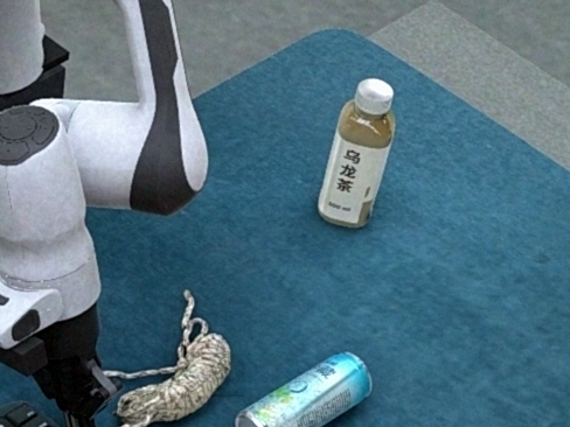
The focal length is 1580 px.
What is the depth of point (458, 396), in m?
1.726
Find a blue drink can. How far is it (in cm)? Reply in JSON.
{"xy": [347, 390], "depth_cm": 164.0}
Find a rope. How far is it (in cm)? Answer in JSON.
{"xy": [133, 404], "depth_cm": 159.1}
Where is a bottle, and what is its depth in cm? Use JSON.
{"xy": [366, 163], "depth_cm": 179.2}
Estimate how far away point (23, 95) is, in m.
1.938
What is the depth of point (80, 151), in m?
1.402
